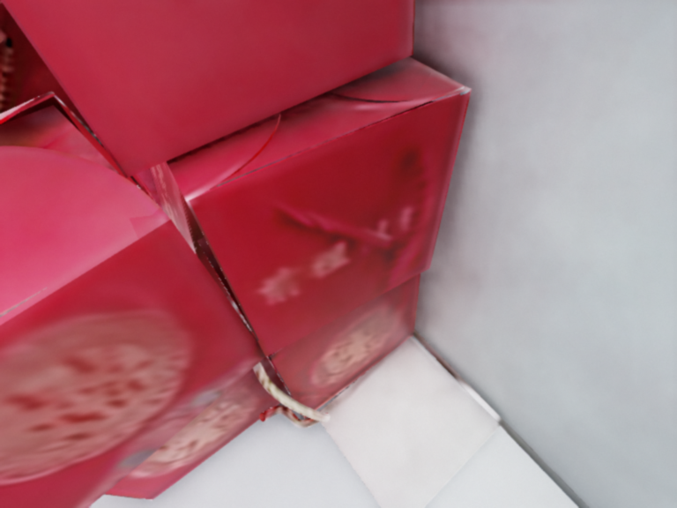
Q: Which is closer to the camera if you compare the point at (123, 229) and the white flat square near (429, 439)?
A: The point at (123, 229)
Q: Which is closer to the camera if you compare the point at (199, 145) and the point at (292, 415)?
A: The point at (199, 145)
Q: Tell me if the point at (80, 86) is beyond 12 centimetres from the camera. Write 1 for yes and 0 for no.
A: 0
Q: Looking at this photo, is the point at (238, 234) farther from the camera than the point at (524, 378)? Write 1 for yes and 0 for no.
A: 0
